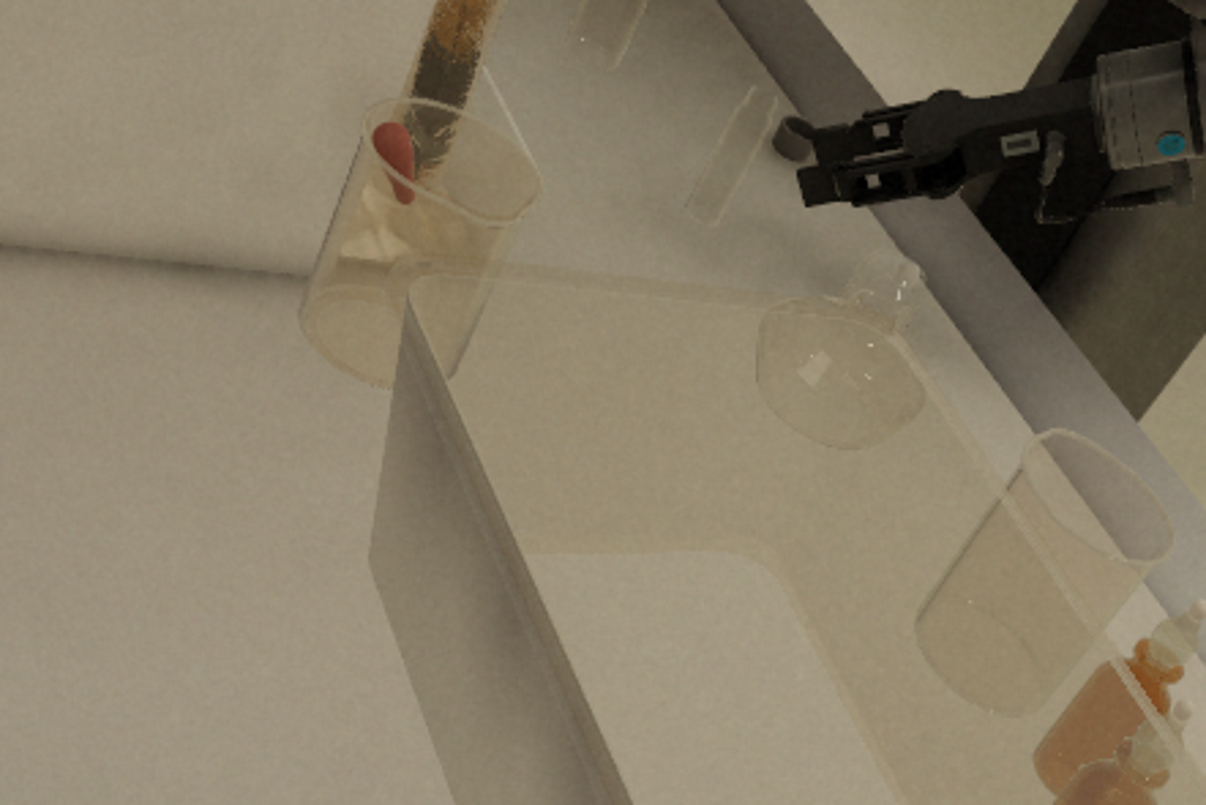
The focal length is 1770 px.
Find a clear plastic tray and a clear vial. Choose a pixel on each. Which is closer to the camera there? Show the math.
Clear plastic tray: pixel (773, 508), depth ≈ 76.1 cm
Clear vial: pixel (743, 129), depth ≈ 91.3 cm
Depths: 76.1 < 91.3
Closer: clear plastic tray
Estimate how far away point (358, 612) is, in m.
0.63
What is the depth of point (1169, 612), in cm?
90.3
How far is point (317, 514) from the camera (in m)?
0.65
